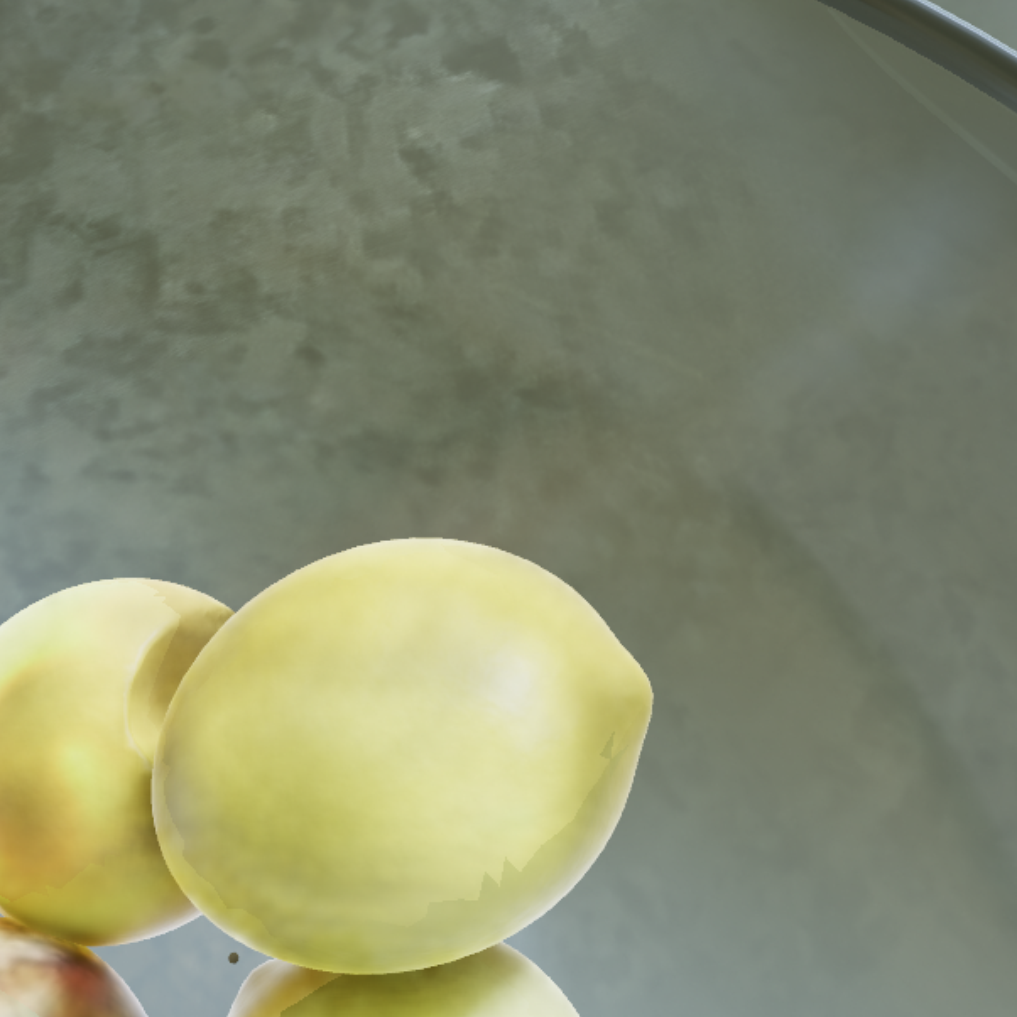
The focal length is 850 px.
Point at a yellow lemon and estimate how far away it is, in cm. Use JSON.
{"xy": [463, 734], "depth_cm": 9.5}
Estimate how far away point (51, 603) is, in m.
0.133
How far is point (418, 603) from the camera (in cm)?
10.7
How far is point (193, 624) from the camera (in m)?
0.137
